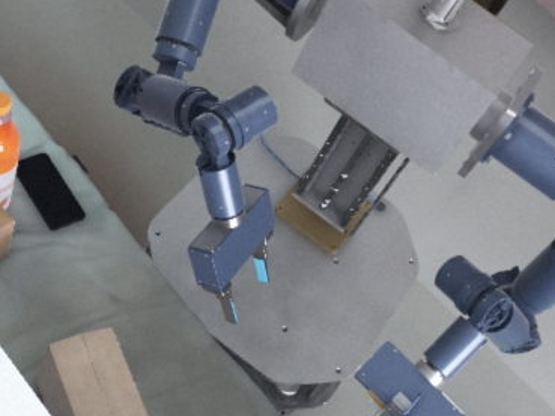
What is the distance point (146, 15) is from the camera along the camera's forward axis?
286.9cm

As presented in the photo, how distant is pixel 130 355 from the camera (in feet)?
5.43

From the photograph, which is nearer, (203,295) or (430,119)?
(430,119)

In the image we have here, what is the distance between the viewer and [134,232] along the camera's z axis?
2411 millimetres

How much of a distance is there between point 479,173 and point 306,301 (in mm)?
1194

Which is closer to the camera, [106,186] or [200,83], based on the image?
[106,186]

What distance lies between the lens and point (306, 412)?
7.490ft

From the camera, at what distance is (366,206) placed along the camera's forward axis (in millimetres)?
2167

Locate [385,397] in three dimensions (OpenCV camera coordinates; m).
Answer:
(0.164, 0.286, 1.394)

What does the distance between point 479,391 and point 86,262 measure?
1244 millimetres

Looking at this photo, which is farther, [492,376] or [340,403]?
[492,376]

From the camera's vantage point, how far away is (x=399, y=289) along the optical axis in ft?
6.83

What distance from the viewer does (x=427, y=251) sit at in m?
2.71

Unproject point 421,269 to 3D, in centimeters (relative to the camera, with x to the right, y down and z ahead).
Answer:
(41.8, 17.8, 266.4)

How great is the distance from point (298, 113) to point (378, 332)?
103.6cm

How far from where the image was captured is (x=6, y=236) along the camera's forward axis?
5.325 feet

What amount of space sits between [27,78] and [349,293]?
1153 mm
